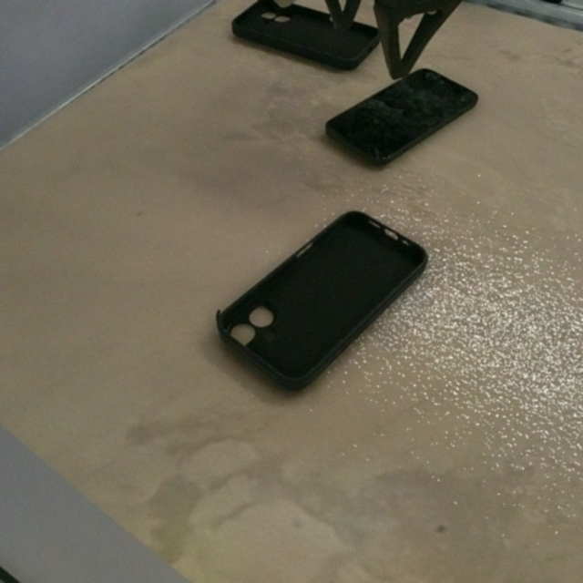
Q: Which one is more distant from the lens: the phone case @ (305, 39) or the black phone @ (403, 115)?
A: The phone case.
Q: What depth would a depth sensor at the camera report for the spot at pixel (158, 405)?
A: About 14.7 inches.
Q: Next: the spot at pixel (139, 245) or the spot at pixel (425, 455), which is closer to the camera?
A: The spot at pixel (425, 455).
